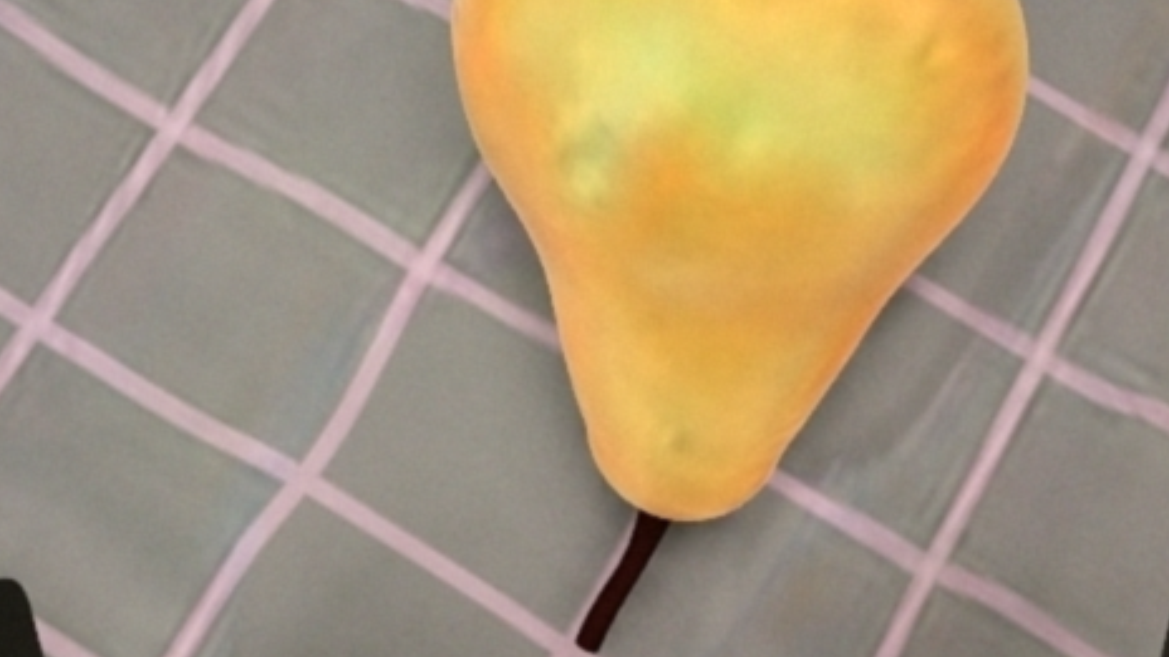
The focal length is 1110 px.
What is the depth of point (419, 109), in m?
0.184
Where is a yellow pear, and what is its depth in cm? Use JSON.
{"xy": [784, 122], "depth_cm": 11.6}
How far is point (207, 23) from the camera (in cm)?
18.4
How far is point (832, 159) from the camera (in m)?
0.119
